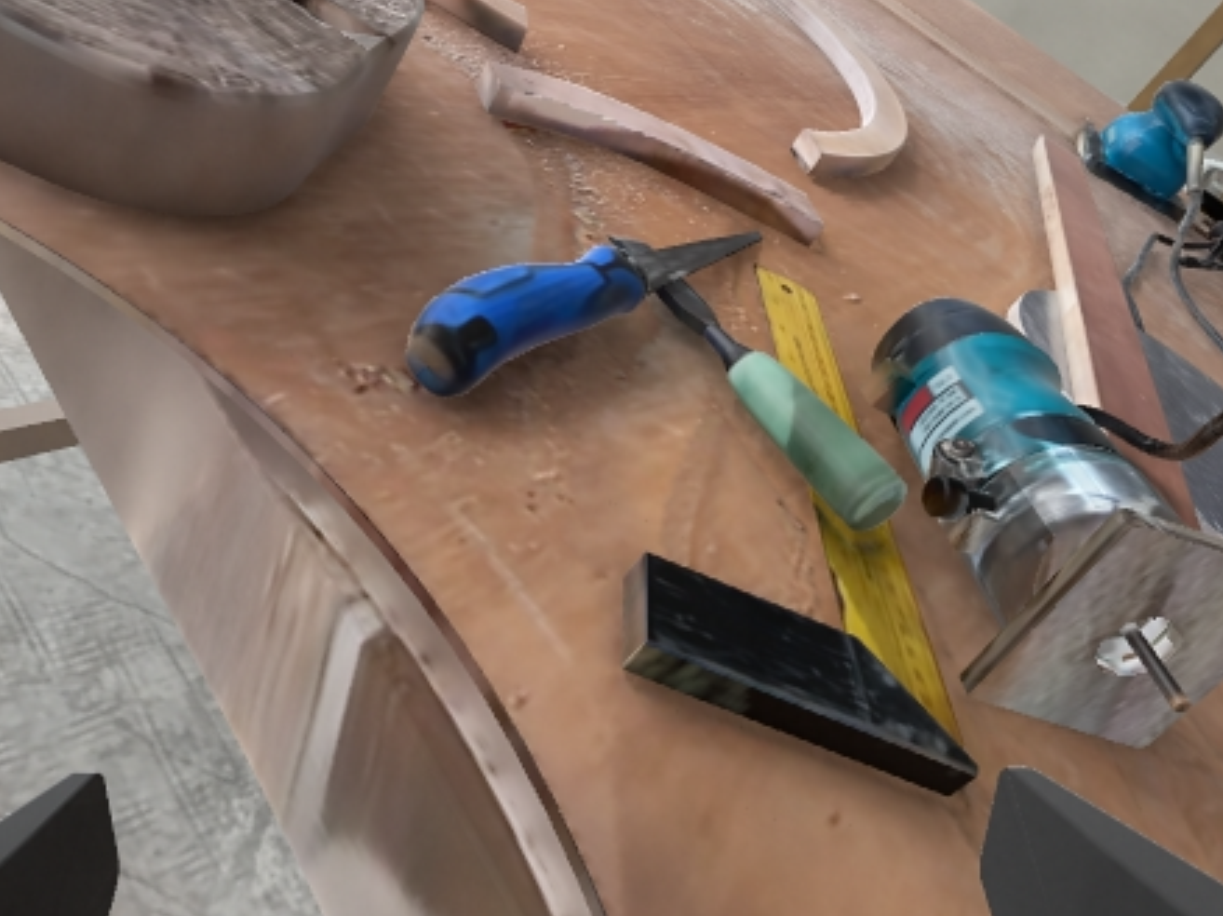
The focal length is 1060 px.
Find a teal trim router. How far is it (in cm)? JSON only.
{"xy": [1095, 599], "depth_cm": 35.3}
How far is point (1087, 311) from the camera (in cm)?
68.4
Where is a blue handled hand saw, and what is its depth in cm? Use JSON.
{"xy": [495, 300], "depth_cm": 37.8}
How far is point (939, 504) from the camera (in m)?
0.40
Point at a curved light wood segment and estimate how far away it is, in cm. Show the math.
Position in the image: (696, 157)
Edges: (480, 76), (820, 219)
Size in pixels = √((820 - 480)² + (219 - 76)²) = 369 px
True size ≈ 21.7 cm
Depth = focal length · true size / size in pixels = 1060 · 21.7 / 369 = 62.3 cm
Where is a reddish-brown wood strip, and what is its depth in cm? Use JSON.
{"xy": [1087, 303], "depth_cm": 70.0}
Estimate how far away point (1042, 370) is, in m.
0.46
